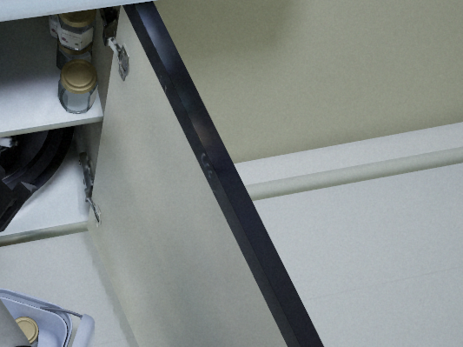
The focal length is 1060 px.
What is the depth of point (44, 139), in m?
1.661
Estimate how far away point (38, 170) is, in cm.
166.9
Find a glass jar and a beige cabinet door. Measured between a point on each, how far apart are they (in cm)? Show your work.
Glass jar: at (77, 101), depth ≈ 139.0 cm
Beige cabinet door: at (210, 236), depth ≈ 111.2 cm
Offset in the image plane ≈ 23.1 cm
Depth offset = 139.0 - 111.2 = 27.8 cm
Total distance = sqrt(offset in the image plane^2 + depth offset^2) = sqrt(23.1^2 + 27.8^2) = 36.1 cm
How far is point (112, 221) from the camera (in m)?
1.545
